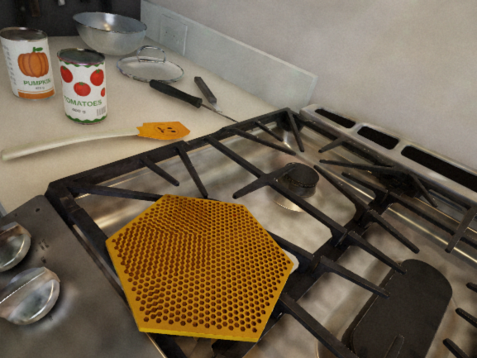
The overall length of the pumpkin container works out to 0.133 m.
The distance from the camera to the orange trivet comes out to 0.305 m.
The physical width of the orange trivet comes out to 0.179 m.
From where the picture was taken, the pumpkin container is about 0.570 m away.
